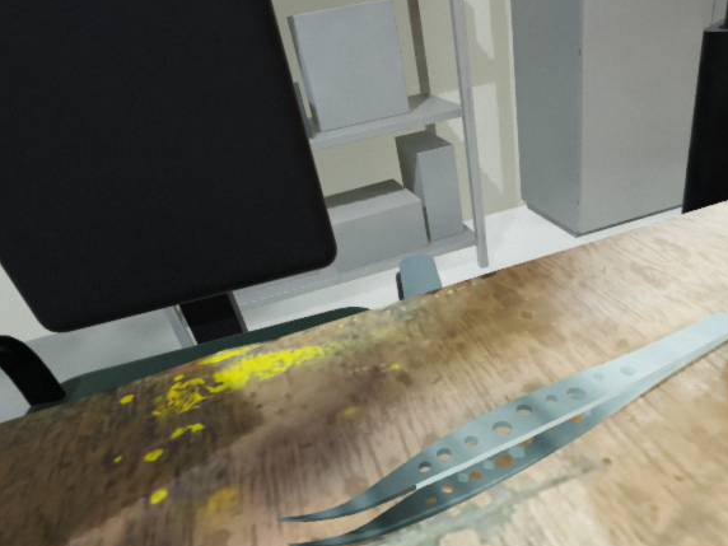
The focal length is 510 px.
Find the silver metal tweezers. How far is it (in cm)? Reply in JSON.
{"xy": [685, 344], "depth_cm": 12.9}
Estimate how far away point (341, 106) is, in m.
1.494
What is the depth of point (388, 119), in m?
1.537
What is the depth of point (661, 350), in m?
0.128
